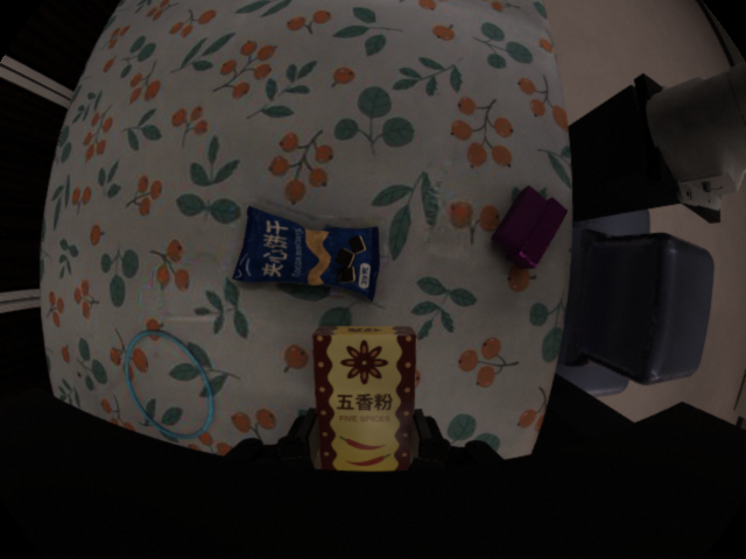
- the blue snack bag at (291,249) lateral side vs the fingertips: left
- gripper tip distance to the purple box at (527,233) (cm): 19
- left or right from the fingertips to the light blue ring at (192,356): left
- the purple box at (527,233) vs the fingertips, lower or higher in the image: higher
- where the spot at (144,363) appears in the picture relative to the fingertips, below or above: above
